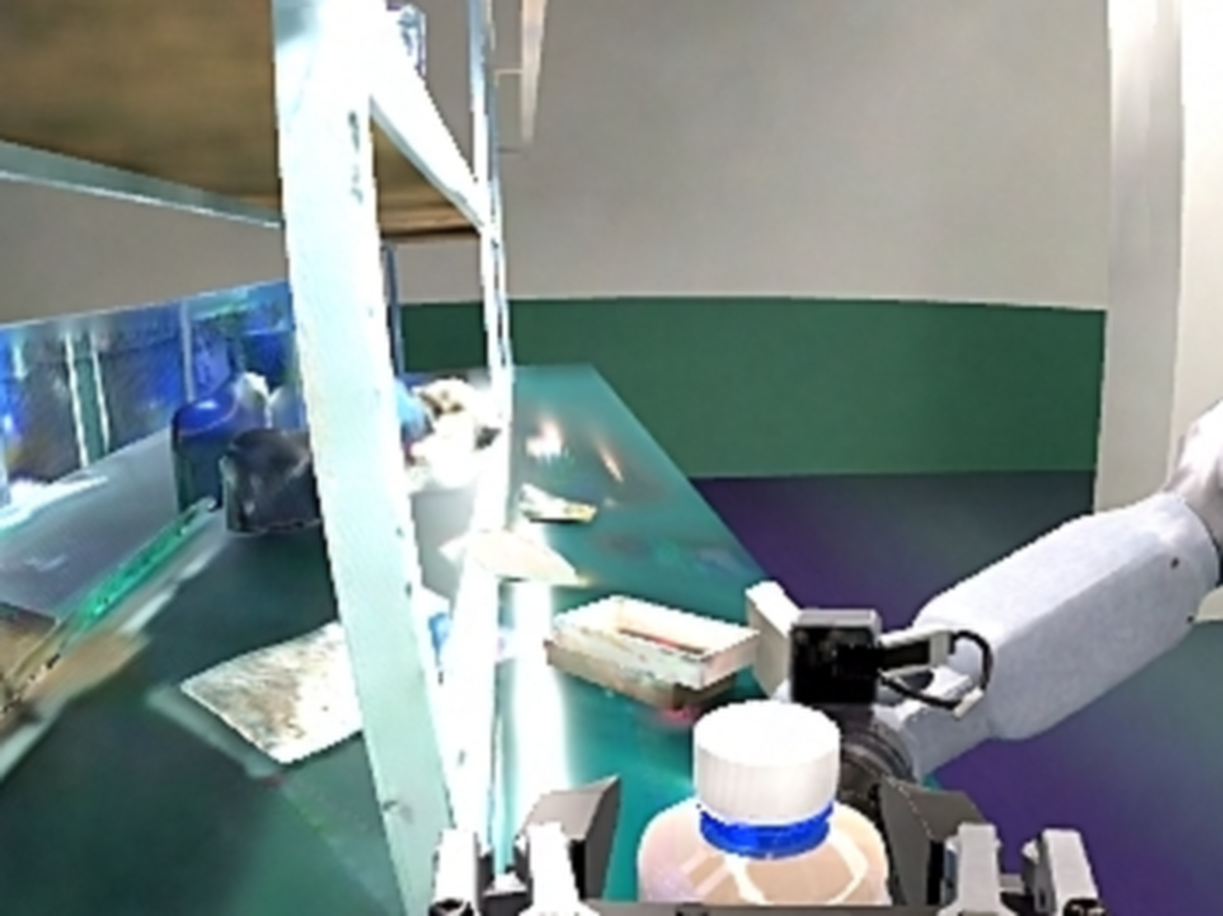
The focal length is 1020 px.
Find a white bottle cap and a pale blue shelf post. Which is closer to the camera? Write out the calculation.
White bottle cap: pixel (757, 750), depth ~ 24.2 cm
Pale blue shelf post: pixel (357, 496), depth ~ 46.1 cm
Depths: 24.2 < 46.1
Closer: white bottle cap
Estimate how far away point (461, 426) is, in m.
2.12
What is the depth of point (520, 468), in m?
1.88
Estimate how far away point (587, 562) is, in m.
1.27
